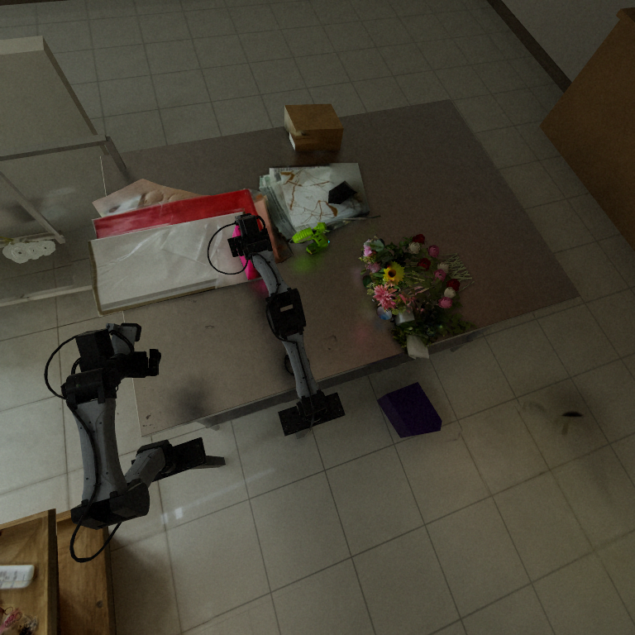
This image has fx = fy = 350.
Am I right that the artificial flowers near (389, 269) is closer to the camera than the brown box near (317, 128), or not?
yes
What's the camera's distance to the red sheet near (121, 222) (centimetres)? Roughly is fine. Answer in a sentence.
Along the camera's viewing axis, the red sheet near (121, 222) is 137 cm out.
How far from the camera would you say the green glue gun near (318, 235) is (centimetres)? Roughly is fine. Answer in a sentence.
As far as I can tell, the green glue gun near (318, 235) is 134 cm from the camera.
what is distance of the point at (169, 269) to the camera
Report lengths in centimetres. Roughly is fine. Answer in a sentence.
Relative to the camera, the point at (169, 269) sits at a depth of 131 cm.
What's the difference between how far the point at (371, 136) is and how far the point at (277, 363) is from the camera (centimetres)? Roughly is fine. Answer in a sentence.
The distance from the camera to the point at (371, 136) minus the distance to the point at (277, 363) comes out to 47 cm.
